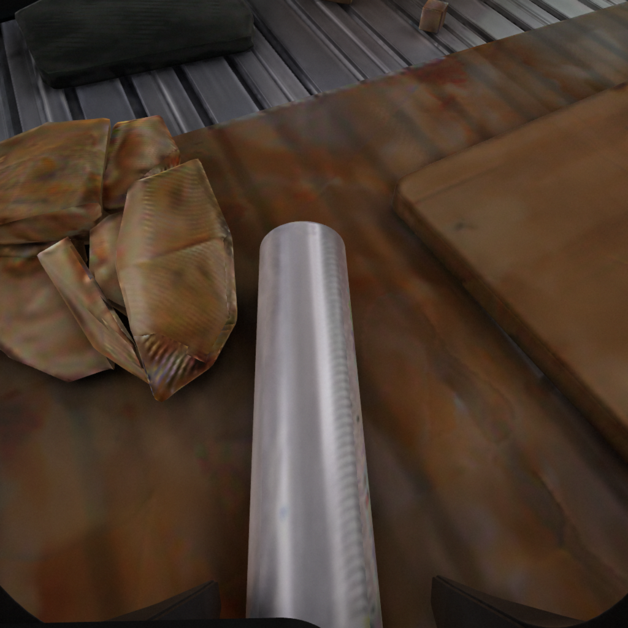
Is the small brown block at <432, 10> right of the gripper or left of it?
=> Right, that's it.
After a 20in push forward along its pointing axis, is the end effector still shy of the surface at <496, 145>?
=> No
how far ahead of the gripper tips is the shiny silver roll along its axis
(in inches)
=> Still 0.6in.
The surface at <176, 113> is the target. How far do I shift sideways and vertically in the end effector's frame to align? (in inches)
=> The sideways and vertical offset from the gripper's axis to the surface at <176, 113> is 3.9in left and 6.4in up.
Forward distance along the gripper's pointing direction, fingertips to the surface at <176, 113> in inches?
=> 9.0in.
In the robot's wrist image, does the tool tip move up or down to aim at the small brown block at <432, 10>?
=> It has to go up to point at the small brown block at <432, 10>.
